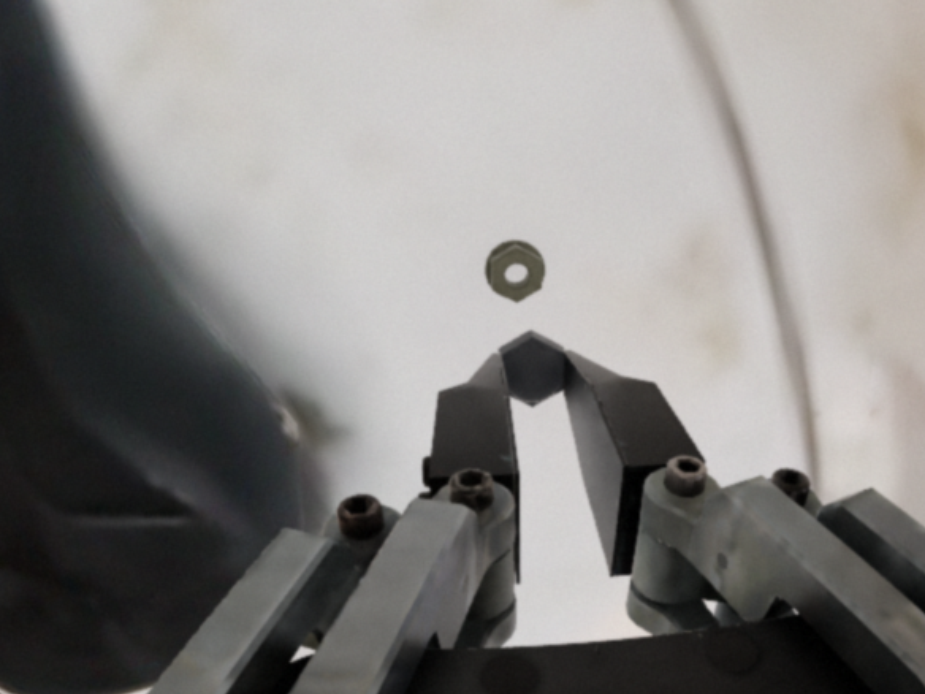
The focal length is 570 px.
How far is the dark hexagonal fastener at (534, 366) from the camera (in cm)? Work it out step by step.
Physical span: about 1.6 cm
Endpoints: (525, 331), (543, 400)
Apparent span = sqrt((543 - 525)^2 + (400 - 331)^2) = 71 px
Depth = focal length * physical span / apparent span = 570 * 1.6 / 71 = 12.8 cm
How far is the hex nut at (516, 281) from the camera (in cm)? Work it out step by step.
Physical span: about 1.6 cm
Endpoints: (516, 245), (516, 302)
Apparent span = 302 - 245 = 57 px
Depth = focal length * physical span / apparent span = 570 * 1.6 / 57 = 16.0 cm
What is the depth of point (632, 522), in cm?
7.9
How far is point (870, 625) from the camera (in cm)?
3.7
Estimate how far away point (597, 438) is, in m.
0.091
